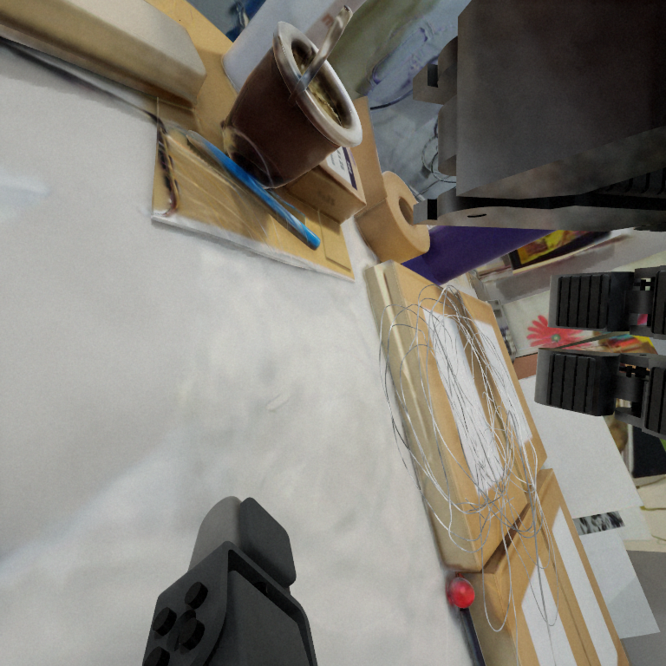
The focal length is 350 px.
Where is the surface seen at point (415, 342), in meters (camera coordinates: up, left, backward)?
(-0.011, -0.095, -0.403)

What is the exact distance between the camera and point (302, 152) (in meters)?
0.29

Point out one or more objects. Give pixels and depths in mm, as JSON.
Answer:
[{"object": "blue pen", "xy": [295, 227], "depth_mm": 338}, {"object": "brown mate cup", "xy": [308, 120], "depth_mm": 265}, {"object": "red-tipped black rod", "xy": [462, 594], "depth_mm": 335}]

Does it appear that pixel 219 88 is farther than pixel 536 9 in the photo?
Yes

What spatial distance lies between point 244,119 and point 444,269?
37.5cm

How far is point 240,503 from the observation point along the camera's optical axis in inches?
3.81

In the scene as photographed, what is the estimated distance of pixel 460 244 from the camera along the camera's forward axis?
0.52 metres

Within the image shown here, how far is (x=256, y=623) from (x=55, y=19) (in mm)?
307

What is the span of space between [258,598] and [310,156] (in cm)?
30.0

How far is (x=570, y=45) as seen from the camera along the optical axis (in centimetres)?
3.4

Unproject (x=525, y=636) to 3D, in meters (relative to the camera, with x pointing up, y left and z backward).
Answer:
(-0.308, -0.195, -0.357)

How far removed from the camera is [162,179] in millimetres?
244

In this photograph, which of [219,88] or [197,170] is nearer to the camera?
[197,170]

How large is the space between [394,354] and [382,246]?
0.16 metres

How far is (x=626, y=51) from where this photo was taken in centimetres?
3.0

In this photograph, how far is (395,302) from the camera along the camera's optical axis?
421mm

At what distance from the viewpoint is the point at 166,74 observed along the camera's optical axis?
259mm
